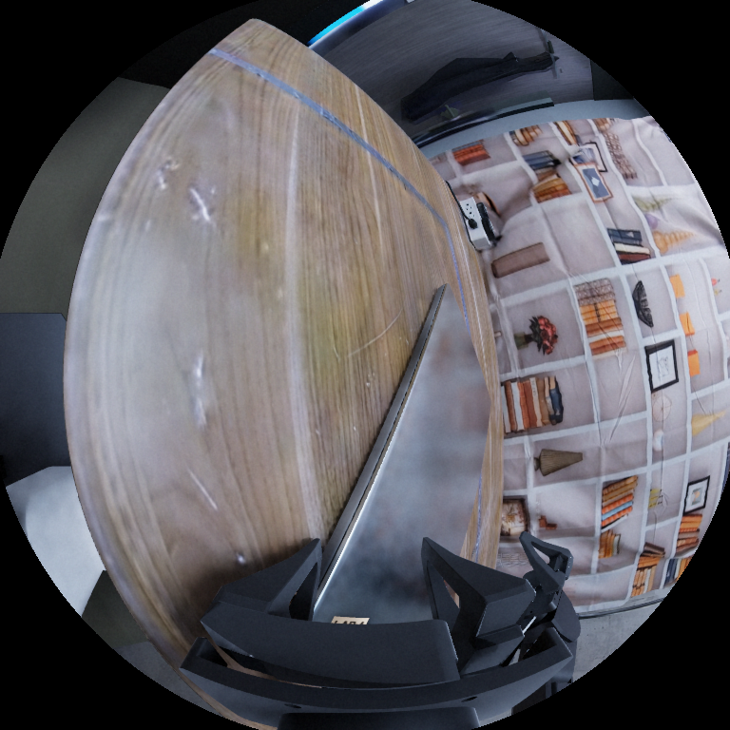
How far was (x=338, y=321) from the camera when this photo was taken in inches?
6.66

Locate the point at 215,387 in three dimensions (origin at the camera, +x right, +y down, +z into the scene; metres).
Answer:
(-0.065, 0.010, 0.101)

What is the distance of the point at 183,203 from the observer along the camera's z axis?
3.51 inches

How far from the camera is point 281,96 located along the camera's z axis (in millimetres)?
139

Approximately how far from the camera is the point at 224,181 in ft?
0.350

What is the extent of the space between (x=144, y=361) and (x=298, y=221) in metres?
0.125

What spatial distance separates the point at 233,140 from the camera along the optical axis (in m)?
0.108

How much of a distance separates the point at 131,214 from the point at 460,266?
494 mm

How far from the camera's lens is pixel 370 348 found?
19.2cm

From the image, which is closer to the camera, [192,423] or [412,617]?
[192,423]

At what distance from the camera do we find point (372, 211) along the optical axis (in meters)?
0.224

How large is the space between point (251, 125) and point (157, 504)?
23.0 cm

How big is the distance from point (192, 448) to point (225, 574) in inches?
2.54

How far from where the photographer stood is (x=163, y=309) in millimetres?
85

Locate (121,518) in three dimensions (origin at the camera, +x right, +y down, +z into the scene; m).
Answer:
(-0.093, 0.059, 0.056)

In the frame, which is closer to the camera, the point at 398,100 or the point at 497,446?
the point at 497,446

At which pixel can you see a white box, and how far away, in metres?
(483, 227), 0.571 metres

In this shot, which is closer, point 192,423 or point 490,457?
point 192,423
